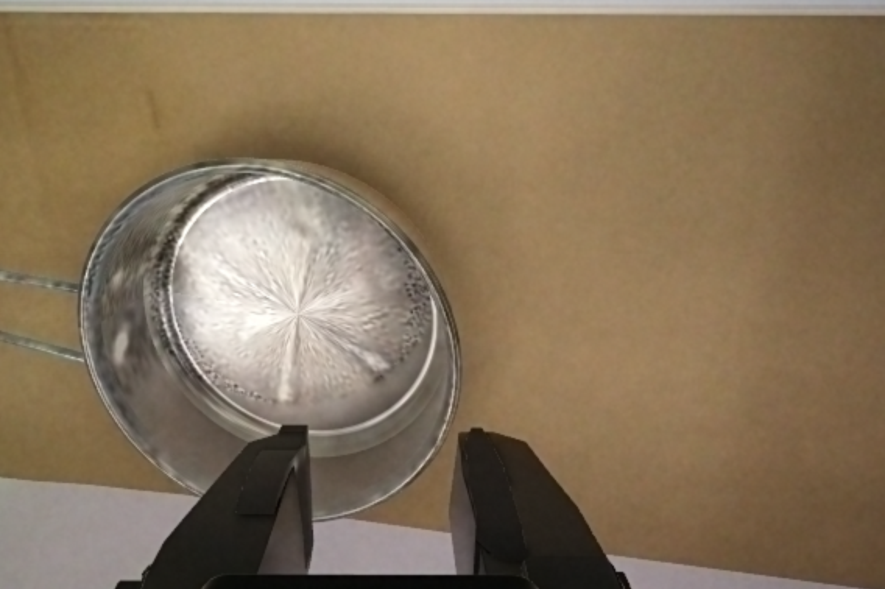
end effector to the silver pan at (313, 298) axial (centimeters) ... 7
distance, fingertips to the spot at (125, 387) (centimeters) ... 9
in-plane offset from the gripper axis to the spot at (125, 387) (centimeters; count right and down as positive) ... [-7, 1]
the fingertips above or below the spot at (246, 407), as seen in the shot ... below
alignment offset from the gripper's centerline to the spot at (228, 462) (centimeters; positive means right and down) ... [-4, 4]
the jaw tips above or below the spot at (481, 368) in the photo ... below
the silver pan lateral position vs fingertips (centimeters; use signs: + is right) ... -2
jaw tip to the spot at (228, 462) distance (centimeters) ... 8
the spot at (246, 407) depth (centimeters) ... 20
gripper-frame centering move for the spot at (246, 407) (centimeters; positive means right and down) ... [-4, 3]
